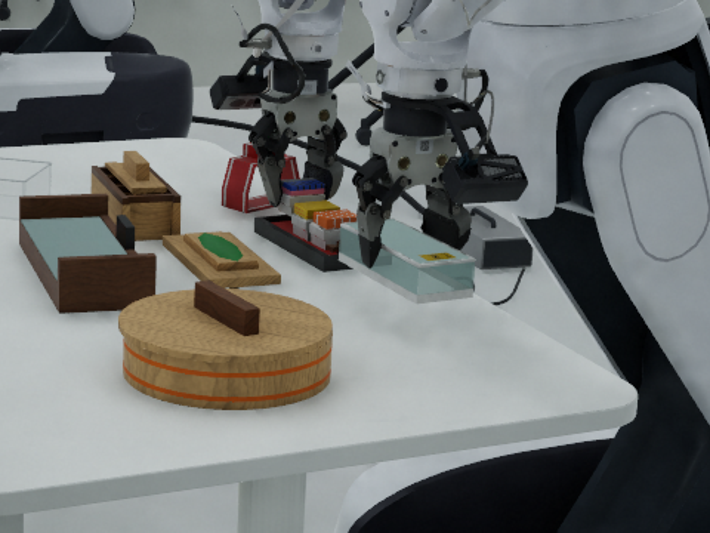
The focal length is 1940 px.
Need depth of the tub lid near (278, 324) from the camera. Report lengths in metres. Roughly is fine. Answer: 1.6
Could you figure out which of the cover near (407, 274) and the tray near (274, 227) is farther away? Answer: tray
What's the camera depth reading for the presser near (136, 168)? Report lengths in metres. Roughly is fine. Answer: 2.0
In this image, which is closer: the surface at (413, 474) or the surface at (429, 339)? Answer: surface at (429, 339)
